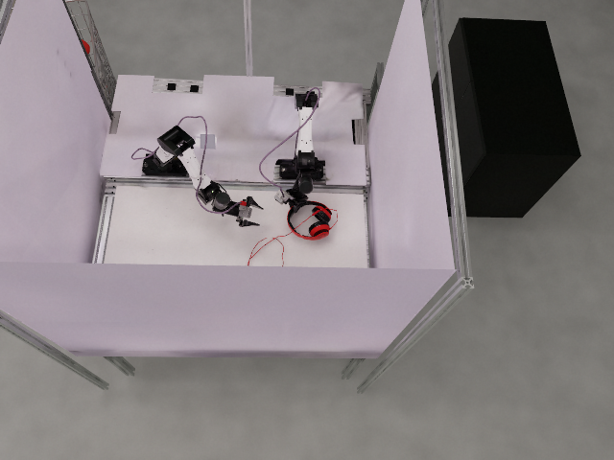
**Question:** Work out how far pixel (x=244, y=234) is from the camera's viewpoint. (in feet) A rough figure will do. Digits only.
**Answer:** 8

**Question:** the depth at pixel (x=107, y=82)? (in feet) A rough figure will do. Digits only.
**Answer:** 10

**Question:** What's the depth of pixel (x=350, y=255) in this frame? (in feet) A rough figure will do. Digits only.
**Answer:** 8

